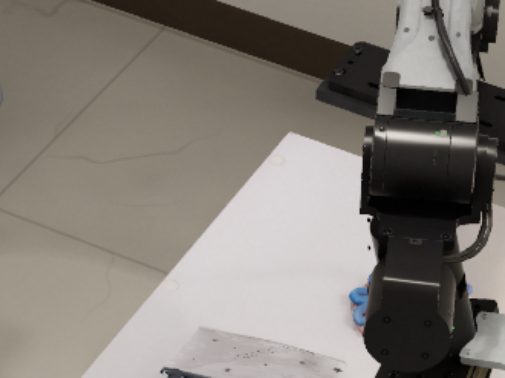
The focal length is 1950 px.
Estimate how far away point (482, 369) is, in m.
1.358
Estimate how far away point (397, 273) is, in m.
1.221
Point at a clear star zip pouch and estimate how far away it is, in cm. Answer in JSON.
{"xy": [222, 357], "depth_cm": 152.9}
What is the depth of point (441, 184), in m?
1.249
